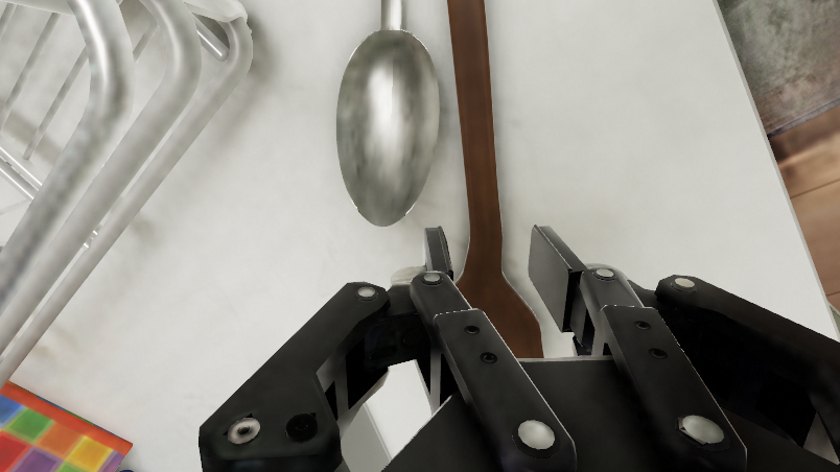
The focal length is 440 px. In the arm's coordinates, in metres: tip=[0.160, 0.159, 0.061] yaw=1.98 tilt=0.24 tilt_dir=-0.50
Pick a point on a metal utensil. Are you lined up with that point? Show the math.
Metal utensil: pixel (374, 164)
Going straight down, the gripper lands at: (483, 183)
Error right in the picture ~ -0.052 m
Error up in the picture ~ 0.014 m
Picture right, in the arm's axes = (cos(yaw), sin(yaw)) = (cos(1.98), sin(1.98)) = (-0.398, 0.917)
Picture up, in the arm's axes = (-sin(yaw), cos(yaw)) = (-0.917, -0.398)
Move = error right * picture right + error up * picture up = -0.052 * (-0.398, 0.917) + 0.014 * (-0.917, -0.398) = (0.008, -0.053) m
Goal = tip + move = (0.160, 0.159) + (0.008, -0.053) = (0.168, 0.106) m
Length of the move = sqrt(0.008**2 + (-0.053)**2) = 0.054 m
Lined up (within 0.02 m)? 0.054 >= 0.02, so no
